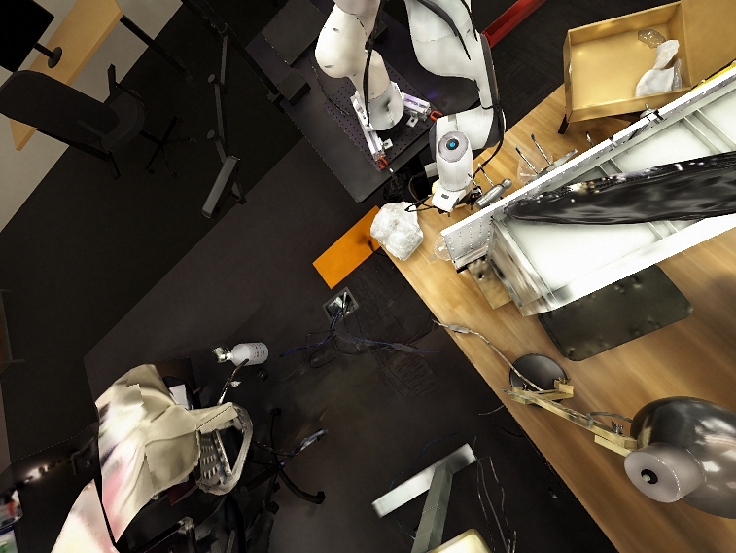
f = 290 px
> The surface at x=706, y=371 — depth (cm)?
73.1 centimeters
> What's the length of the vector from the peg board seen at x=696, y=128 to the hammer seen at x=500, y=188 (cm)?
31.5 centimeters
> Report the depth value at the desk lamp seen at x=706, y=457. I need it in cm.
36.3 centimeters
> Where along the depth axis is the peg board seen at x=696, y=128, counting from the camera (cm)?
49.6 centimeters
> How far does the hammer seen at x=500, y=188 lie from the point of view of this shot (cm)?
61.4 centimeters
> Does the surface at x=267, y=185 appear closer to the camera than the surface at x=666, y=25 in this picture? True or false?
False
